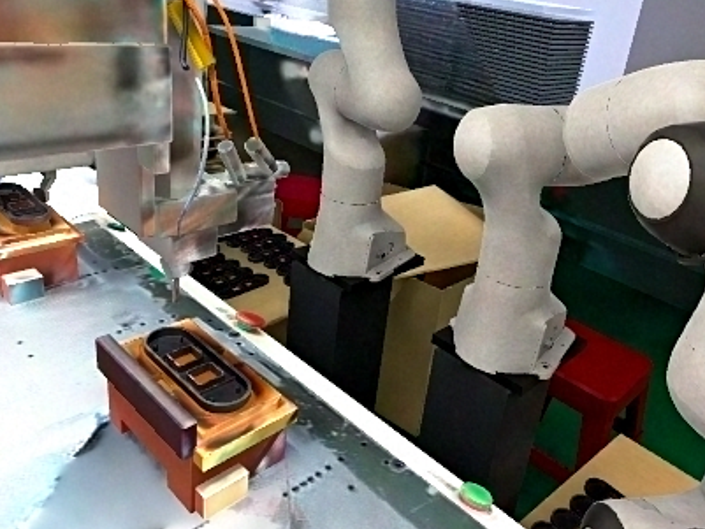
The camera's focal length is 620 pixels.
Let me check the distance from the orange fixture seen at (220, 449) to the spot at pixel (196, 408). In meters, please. 0.047
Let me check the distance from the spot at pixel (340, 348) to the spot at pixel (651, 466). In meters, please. 0.606
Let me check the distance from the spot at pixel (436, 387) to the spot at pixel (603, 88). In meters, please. 0.541
